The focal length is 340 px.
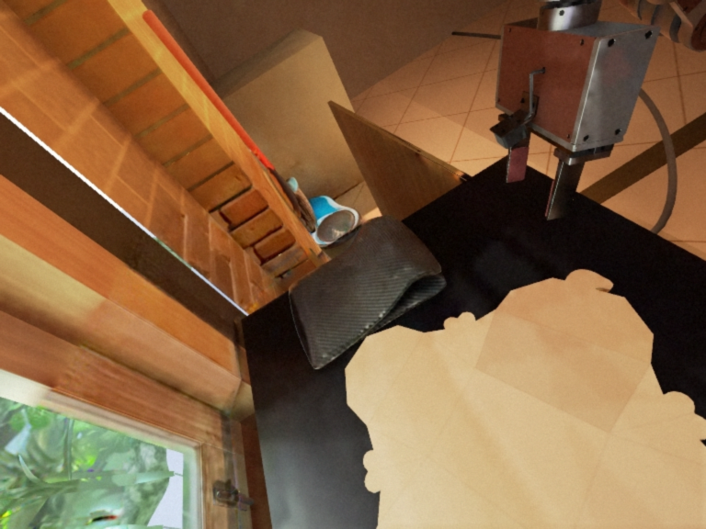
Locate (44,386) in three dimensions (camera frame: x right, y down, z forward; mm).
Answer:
(-318, 125, 353)

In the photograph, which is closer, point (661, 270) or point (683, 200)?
point (661, 270)

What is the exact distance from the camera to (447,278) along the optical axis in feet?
1.585

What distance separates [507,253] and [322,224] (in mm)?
1528

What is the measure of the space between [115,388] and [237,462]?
0.787 feet

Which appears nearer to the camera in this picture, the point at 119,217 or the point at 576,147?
the point at 576,147

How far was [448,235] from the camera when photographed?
0.532m

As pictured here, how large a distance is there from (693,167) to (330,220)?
1703mm

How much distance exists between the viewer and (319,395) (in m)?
0.451

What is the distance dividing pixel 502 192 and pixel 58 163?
0.628 metres

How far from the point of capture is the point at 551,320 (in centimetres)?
35.0

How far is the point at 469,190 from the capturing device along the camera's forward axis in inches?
22.64

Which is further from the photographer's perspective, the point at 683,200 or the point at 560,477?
the point at 683,200

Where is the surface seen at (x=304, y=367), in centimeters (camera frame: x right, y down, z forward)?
(-6.9, 14.7, 48.7)

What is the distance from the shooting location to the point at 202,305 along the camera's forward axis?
0.582 meters

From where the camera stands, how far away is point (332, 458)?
39.4 cm

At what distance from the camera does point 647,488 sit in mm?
250
